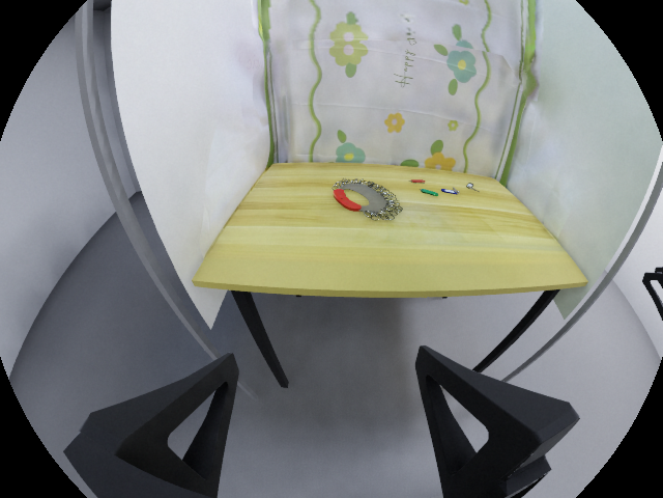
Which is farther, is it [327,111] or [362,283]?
[327,111]

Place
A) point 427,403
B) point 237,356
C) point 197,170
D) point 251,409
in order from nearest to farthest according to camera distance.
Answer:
point 427,403
point 197,170
point 251,409
point 237,356

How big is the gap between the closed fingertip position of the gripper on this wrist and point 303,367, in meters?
1.032

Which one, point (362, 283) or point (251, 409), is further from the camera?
point (251, 409)

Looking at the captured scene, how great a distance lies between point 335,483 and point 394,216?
0.979 metres

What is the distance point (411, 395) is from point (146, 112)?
1.236m

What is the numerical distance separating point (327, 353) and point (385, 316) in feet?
1.211

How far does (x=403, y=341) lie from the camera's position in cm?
110.1

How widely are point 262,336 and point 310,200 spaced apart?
40.1cm

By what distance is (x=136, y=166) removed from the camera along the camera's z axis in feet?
0.815

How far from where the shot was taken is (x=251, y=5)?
0.432 metres

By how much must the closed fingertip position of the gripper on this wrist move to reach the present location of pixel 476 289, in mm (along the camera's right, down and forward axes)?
(283, 25, 298)

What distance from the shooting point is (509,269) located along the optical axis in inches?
17.42

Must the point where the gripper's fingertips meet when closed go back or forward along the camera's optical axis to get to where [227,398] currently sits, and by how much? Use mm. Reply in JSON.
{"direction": "back", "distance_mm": 18}

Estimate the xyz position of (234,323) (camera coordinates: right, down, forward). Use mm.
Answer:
(-521, 398, 1178)

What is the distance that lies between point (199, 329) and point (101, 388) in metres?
1.151

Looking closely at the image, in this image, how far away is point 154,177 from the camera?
29.4 cm

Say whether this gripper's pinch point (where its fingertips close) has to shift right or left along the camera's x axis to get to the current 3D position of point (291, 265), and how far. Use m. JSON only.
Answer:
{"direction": "left", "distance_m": 0.074}

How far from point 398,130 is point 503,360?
124.0cm

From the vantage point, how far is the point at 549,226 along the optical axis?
0.557 m

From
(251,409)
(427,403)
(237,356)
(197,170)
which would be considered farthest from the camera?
(237,356)

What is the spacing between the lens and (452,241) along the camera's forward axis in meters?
0.519

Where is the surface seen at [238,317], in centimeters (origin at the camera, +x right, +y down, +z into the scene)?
(-50.5, 37.5, 120.5)

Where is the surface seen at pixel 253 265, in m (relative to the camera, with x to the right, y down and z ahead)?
(-0.154, 0.032, 0.456)

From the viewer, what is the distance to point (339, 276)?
0.435 meters

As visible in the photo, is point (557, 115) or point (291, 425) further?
point (291, 425)

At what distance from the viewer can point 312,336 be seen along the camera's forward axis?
113.5cm
